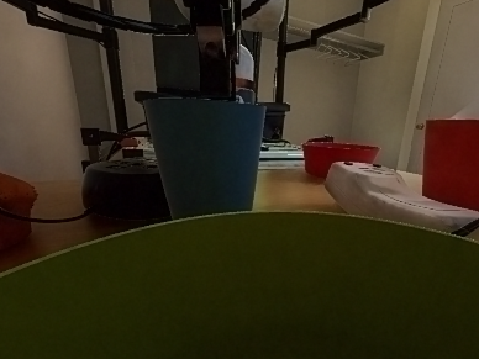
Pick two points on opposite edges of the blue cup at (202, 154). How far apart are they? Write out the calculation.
True span ~ 6.2 cm
Opposite edges: (157, 160), (260, 147)
Span in pixels = sqrt((260 - 157)**2 + (160 - 147)**2) = 104 px
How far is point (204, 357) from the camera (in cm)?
7.5
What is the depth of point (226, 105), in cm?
12.8
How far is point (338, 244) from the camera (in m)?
0.077
